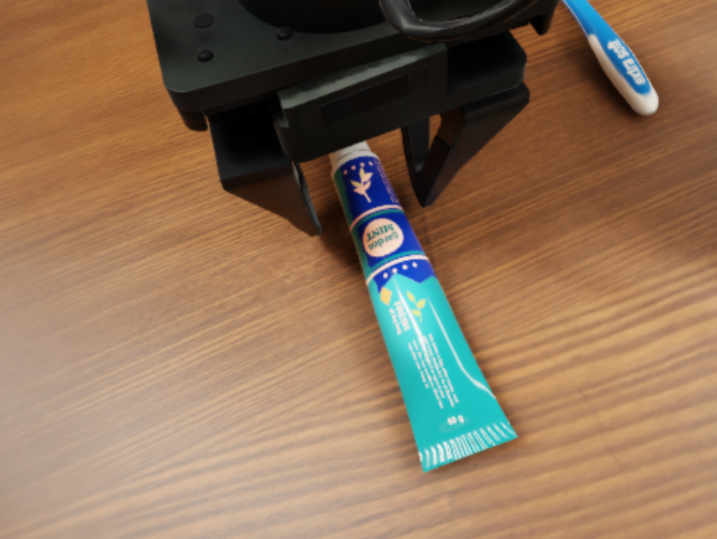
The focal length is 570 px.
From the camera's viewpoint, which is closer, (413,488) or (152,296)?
(413,488)

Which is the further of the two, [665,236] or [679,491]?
[665,236]

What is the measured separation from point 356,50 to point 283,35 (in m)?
0.018

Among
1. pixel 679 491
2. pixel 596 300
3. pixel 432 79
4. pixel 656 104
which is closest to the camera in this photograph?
pixel 432 79

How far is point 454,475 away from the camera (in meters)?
0.202

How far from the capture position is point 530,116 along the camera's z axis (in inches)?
10.52

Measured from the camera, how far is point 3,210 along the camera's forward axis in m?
0.259

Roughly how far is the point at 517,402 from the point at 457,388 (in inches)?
1.15

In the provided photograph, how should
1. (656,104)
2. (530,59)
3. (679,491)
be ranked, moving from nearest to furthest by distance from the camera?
(679,491) → (656,104) → (530,59)

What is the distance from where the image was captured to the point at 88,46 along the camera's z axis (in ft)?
0.979

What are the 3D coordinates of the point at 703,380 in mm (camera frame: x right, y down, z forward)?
(129, 41, 213)

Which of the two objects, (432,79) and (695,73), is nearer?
(432,79)

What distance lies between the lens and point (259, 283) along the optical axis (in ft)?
0.780

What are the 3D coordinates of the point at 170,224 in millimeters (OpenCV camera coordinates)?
(-82, -19, 252)

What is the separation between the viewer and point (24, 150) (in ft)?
0.894

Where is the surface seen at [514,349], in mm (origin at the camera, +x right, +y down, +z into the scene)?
(60, 31, 221)

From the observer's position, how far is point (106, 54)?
295mm

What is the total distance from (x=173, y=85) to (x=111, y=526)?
15.6 centimetres

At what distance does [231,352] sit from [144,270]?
0.180 ft

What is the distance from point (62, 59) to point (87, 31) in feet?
0.067

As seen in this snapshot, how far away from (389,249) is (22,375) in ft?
0.505

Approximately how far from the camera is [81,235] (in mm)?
252

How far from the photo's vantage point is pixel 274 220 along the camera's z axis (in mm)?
250
